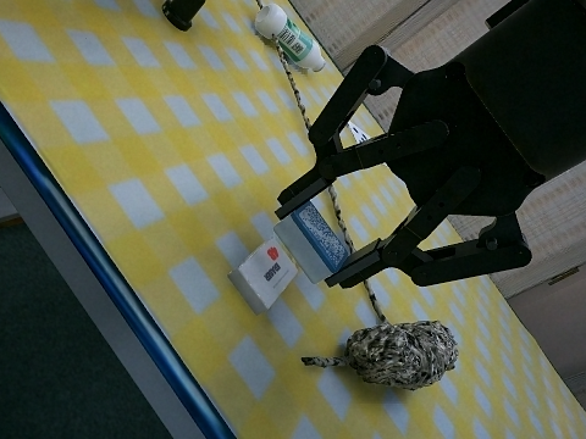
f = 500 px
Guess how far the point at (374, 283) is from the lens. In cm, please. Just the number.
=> 47.3
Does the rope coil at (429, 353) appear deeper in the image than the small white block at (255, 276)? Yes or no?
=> yes
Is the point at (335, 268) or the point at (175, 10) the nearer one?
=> point at (335, 268)
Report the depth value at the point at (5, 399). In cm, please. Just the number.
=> 85.9
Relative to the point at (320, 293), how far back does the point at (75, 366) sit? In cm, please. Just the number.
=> 61.9
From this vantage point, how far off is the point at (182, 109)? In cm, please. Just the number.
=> 36.9
